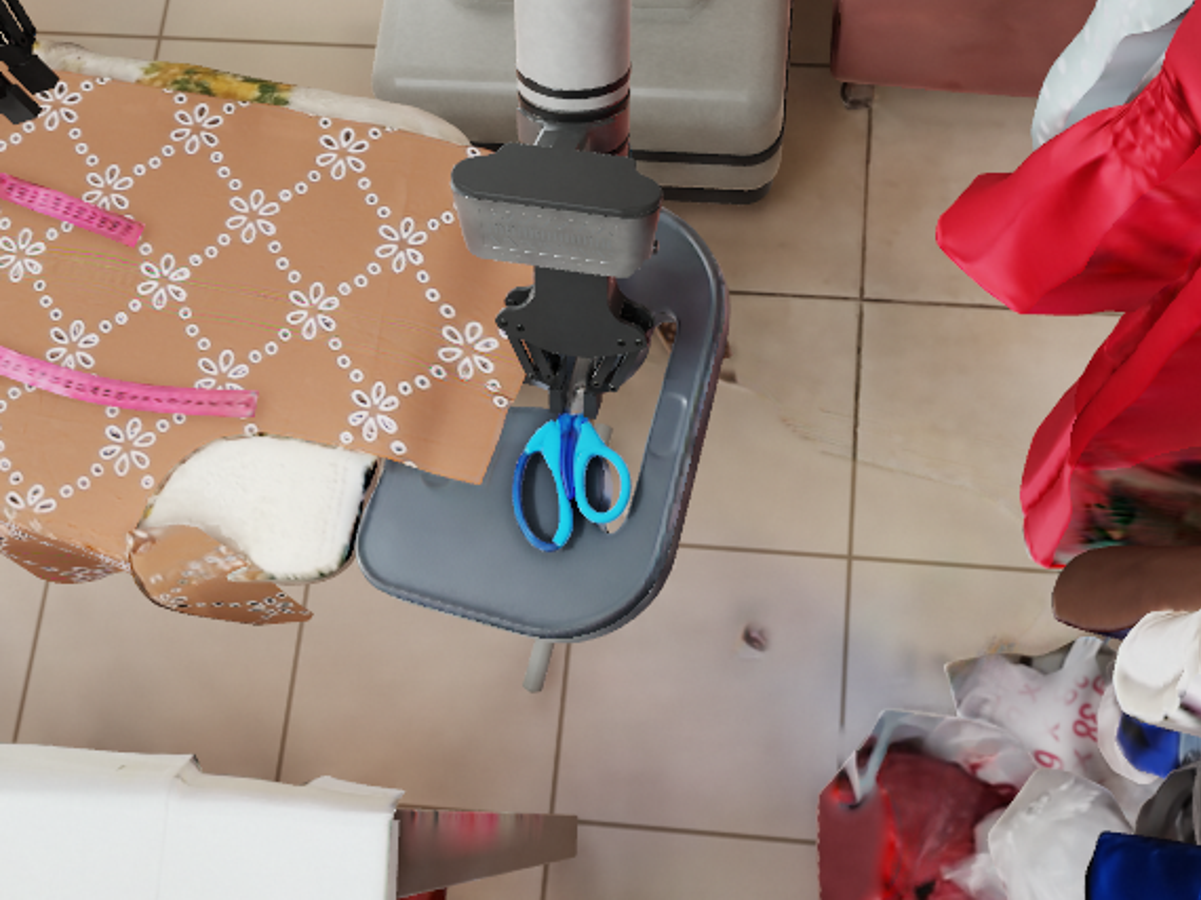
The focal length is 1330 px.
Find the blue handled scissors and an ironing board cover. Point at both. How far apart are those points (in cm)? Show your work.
Blue handled scissors: pixel (569, 452), depth ≈ 81.3 cm
Ironing board cover: pixel (310, 485), depth ≈ 81.7 cm
Difference across the image ≈ 16.1 cm
Depth difference = 81.7 - 81.3 = 0.4 cm
Distance = sqrt(difference across the image^2 + depth difference^2) = sqrt(16.1^2 + 0.4^2) = 16.1 cm
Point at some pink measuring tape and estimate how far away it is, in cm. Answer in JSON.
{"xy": [218, 401], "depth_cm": 83.7}
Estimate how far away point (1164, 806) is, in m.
1.245
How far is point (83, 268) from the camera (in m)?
0.877
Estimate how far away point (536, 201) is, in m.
0.603
